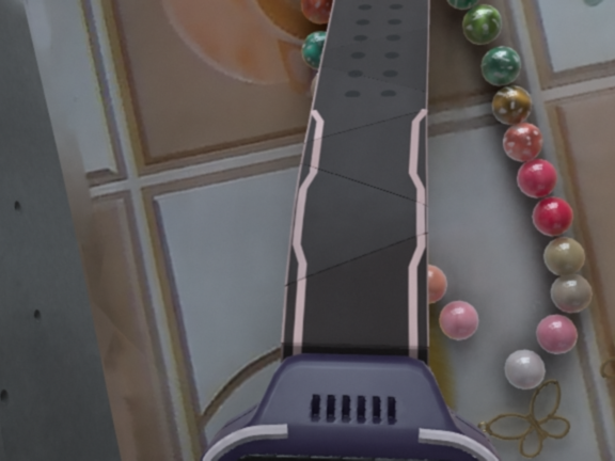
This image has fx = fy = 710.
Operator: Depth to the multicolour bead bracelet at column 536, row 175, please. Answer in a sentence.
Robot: In camera coordinates, the multicolour bead bracelet at column 536, row 175 has a depth of 16.5cm.
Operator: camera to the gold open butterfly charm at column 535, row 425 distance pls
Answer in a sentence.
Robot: Looking through the camera, the gold open butterfly charm at column 535, row 425 is about 17.1cm away.
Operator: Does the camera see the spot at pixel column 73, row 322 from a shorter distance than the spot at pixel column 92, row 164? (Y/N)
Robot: N.
